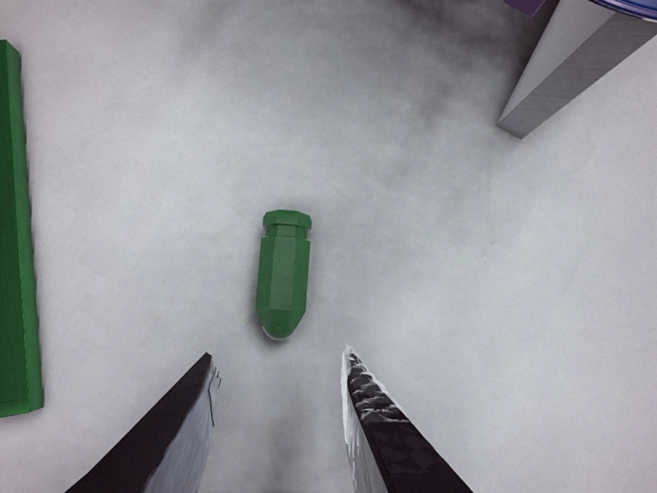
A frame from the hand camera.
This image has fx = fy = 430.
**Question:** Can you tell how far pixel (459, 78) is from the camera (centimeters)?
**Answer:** The distance from the camera to pixel (459, 78) is 17.7 cm.

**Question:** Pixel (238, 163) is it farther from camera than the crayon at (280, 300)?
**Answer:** Yes.

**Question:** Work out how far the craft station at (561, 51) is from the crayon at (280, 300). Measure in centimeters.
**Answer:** Taking depth into account, the craft station at (561, 51) and the crayon at (280, 300) are 12.2 cm apart.

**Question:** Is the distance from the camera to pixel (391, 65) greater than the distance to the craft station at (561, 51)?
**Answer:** Yes.

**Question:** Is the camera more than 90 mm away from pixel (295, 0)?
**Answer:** Yes.

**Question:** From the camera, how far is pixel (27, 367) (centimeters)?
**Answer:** Pixel (27, 367) is at a depth of 13.8 cm.

